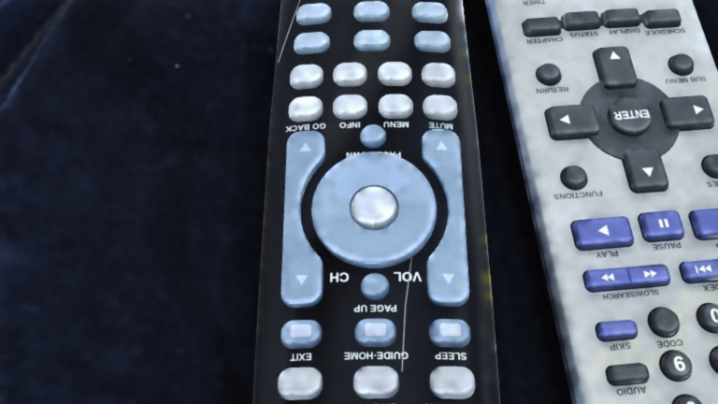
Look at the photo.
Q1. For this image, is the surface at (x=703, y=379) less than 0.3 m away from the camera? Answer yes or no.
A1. yes

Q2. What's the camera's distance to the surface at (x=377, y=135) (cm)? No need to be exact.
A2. 17 cm

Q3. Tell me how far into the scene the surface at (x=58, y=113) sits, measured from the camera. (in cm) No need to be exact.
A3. 21 cm

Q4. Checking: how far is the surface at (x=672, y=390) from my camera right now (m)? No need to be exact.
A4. 0.15 m

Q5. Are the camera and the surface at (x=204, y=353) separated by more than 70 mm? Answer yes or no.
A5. yes

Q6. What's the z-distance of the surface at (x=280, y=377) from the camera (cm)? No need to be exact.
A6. 15 cm

